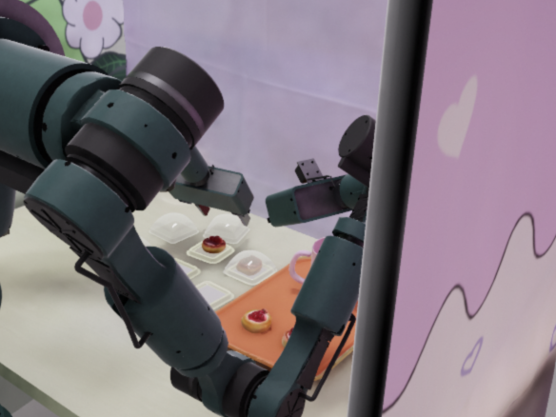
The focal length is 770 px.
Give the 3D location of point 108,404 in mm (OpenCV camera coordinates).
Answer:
(-223, 257, 1014)

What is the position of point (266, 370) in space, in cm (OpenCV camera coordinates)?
(-1.2, 16.7, 79.7)

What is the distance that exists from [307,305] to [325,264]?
4.6 cm

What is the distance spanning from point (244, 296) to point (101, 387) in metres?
0.294

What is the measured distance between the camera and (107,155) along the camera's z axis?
1.777 ft

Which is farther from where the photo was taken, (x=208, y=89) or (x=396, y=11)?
(x=208, y=89)

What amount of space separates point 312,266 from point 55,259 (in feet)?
2.258

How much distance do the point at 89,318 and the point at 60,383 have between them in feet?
0.514

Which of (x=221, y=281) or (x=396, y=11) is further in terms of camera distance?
(x=221, y=281)

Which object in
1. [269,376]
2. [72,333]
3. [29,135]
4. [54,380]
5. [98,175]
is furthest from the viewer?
[72,333]

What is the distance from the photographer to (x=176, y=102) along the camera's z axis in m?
0.567

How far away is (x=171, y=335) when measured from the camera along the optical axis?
65.7 centimetres

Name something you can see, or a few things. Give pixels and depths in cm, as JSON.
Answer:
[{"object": "egg tart", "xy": [220, 244], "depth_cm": 138.4}, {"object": "clear lid", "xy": [181, 226], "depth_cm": 142.9}]

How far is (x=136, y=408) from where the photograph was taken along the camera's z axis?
1.008 meters

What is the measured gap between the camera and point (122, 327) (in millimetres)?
1173

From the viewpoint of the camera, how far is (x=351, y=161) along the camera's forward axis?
818mm

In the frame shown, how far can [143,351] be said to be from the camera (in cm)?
111.9

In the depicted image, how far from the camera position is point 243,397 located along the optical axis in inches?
30.45
